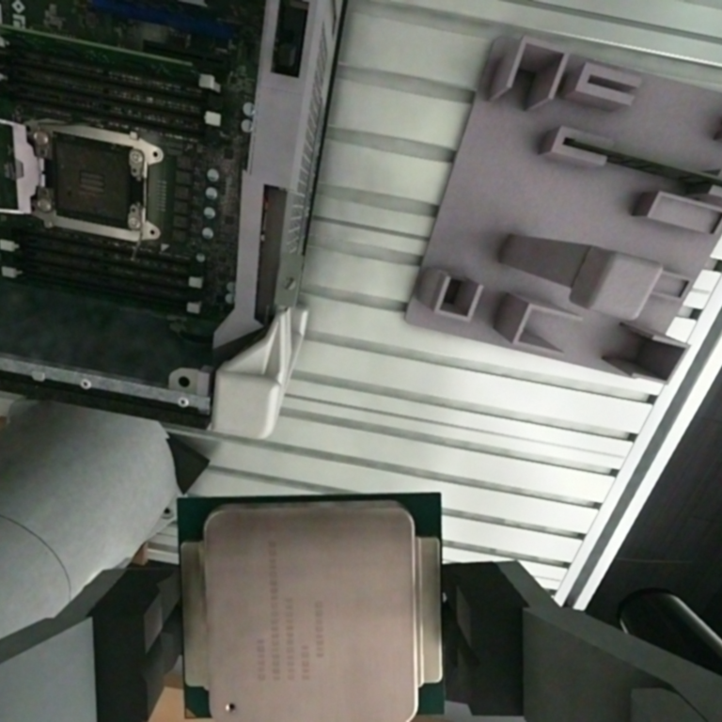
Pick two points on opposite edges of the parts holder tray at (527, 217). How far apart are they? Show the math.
Actual size ≈ 20.6 cm
Edge pixels: (562, 361), (644, 72)
Size in pixels = √((644 − 562)² + (361 − 72)²) = 300 px
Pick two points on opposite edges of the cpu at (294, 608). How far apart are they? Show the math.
Actual size ≈ 5.1 cm
Edge pixels: (180, 611), (443, 606)
Size in pixels = √((443 − 180)² + (611 − 606)²) = 263 px
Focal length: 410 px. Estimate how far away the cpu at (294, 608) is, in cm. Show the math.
Depth = focal length × actual size ÷ size in pixels = 410 × 5.1 ÷ 263 = 8.0 cm
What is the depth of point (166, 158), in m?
0.305
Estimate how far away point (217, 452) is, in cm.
41.4
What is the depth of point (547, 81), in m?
0.264
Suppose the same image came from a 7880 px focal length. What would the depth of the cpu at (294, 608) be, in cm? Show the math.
Depth = focal length × actual size ÷ size in pixels = 7880 × 5.1 ÷ 263 = 152.8 cm
